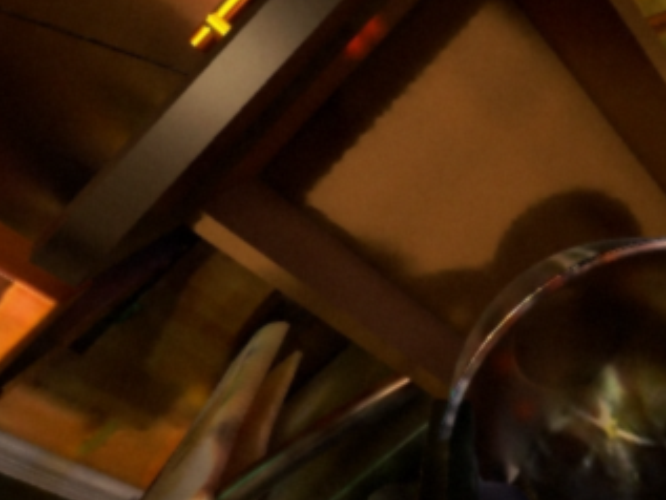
What's the camera depth reading for the surface at column 545, row 99? Tell me briefly.
It's roughly 24.7cm from the lens.

Judging by depth only, is the surface at column 34, row 227 nearer to the viewer than the surface at column 379, row 55? Reply YES or NO.
NO.

camera to the surface at column 28, row 125 distance pls
Tell me briefly.
Around 107.0cm.

Work out how far the surface at column 248, row 360 is from the camera's viewpoint. Tell me briefly.
I'd say 60.0cm.

